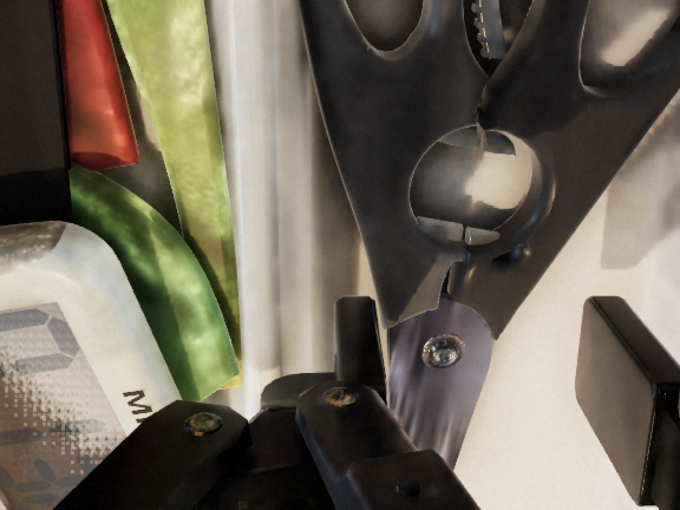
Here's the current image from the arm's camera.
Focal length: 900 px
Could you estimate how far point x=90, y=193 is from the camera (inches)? about 6.8 in
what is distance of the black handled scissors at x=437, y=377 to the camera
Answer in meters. about 0.194 m
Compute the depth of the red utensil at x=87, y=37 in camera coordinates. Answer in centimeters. about 16.0 cm
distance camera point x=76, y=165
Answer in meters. about 0.172 m
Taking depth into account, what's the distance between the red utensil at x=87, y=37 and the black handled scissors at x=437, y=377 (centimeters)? about 9.8 cm
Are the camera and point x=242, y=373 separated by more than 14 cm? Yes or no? yes
